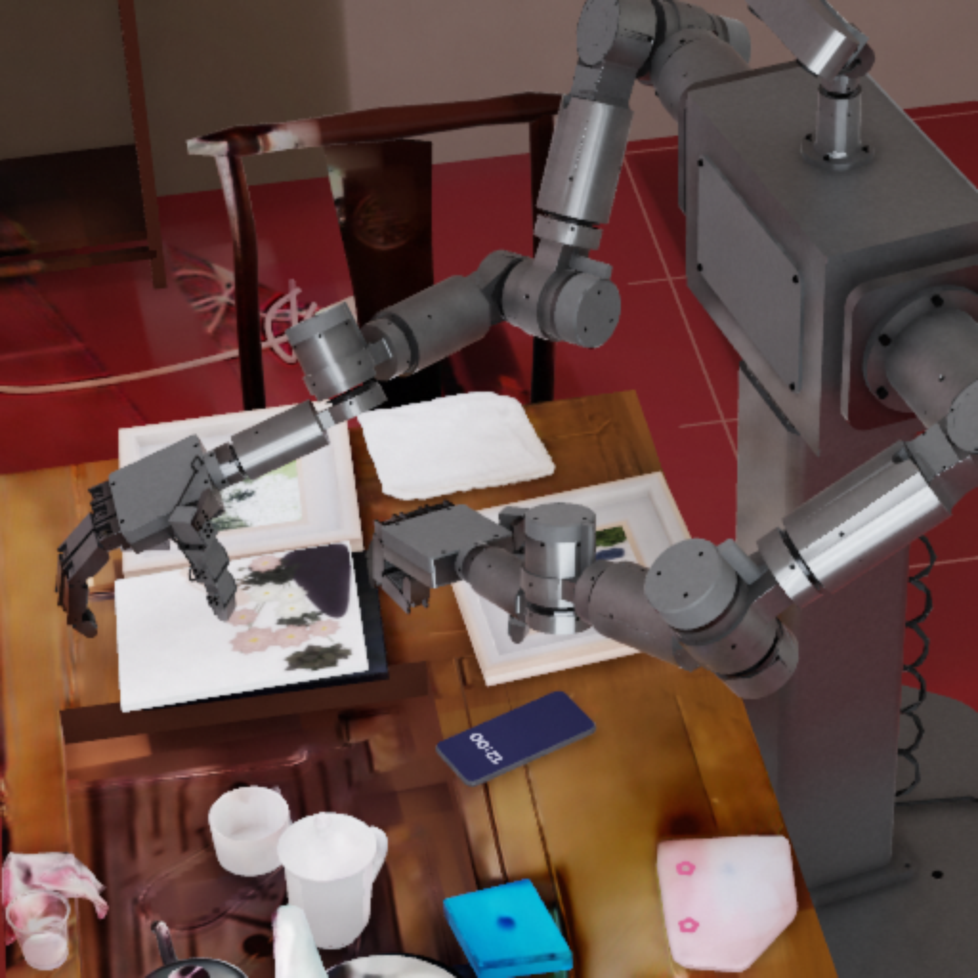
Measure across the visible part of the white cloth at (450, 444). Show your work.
Real size ~ 18.7 cm
Endpoints: (372, 460), (534, 429)
Size in the image = sqrt((534 - 372)**2 + (460 - 429)**2) = 165 px
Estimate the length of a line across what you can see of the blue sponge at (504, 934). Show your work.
Real size ~ 8.9 cm
Endpoints: (460, 945), (553, 922)
Size in the image = sqrt((553 - 460)**2 + (945 - 922)**2) = 96 px
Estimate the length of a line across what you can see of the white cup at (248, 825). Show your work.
Real size ~ 9.1 cm
Endpoints: (248, 786), (248, 876)
Size in the image = 876 - 786 = 90 px
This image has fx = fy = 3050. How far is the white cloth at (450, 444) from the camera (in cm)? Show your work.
Distance = focal length * real size / size in the image = 3050 * 18.7 / 165 = 345.7 cm
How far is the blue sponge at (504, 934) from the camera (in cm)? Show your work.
Distance = focal length * real size / size in the image = 3050 * 8.9 / 96 = 282.8 cm
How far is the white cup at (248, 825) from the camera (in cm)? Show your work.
Distance = focal length * real size / size in the image = 3050 * 9.1 / 90 = 308.4 cm
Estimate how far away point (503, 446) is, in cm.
343.3
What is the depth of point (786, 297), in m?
2.799
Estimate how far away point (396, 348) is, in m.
3.088
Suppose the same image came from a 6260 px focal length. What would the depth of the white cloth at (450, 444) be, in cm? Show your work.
Distance = focal length * real size / size in the image = 6260 * 18.7 / 165 = 709.5 cm
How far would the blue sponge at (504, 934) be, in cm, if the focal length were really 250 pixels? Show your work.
Distance = focal length * real size / size in the image = 250 * 8.9 / 96 = 23.2 cm
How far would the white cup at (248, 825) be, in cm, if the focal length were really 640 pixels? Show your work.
Distance = focal length * real size / size in the image = 640 * 9.1 / 90 = 64.7 cm
